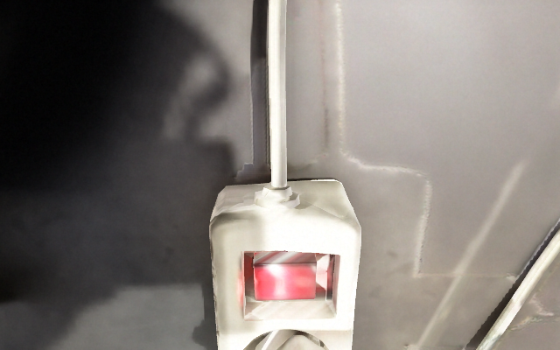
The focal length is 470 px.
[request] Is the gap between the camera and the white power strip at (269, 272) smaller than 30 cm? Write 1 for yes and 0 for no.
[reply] 1
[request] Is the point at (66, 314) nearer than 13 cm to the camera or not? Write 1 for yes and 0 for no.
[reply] 0
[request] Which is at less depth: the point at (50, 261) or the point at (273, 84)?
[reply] point at (273, 84)
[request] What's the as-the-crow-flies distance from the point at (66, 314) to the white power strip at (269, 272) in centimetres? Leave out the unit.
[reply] 11.3
